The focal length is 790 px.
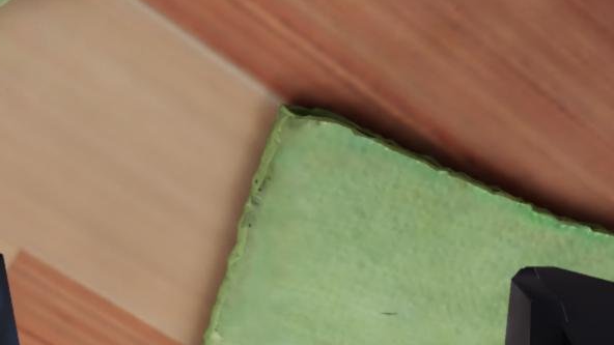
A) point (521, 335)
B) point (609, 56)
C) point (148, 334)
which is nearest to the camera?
point (521, 335)

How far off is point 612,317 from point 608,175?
0.098 metres

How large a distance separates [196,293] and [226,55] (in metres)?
0.053

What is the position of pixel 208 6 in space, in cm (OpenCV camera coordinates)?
(-1.8, -3.1, 14.9)

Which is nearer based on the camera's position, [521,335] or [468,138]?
[521,335]

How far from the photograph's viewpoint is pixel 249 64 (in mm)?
153

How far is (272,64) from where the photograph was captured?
0.500ft

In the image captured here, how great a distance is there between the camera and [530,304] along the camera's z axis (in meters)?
0.070

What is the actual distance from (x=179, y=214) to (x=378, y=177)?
1.67 inches

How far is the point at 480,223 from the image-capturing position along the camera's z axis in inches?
6.13

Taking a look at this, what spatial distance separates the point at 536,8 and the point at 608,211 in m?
0.046

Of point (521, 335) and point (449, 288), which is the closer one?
point (521, 335)

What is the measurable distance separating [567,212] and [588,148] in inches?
0.57

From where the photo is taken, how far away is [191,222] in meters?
0.165

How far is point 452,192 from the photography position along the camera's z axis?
0.153 m

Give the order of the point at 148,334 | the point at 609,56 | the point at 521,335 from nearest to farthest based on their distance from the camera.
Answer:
the point at 521,335, the point at 609,56, the point at 148,334

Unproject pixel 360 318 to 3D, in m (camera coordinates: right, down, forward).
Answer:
(0.011, 0.030, 0.164)

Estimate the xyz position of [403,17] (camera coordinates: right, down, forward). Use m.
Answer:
(0.018, -0.029, 0.149)

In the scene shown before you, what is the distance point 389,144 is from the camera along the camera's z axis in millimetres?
151

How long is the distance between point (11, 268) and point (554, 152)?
116mm

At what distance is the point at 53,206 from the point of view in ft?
0.538

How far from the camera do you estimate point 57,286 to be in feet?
0.560
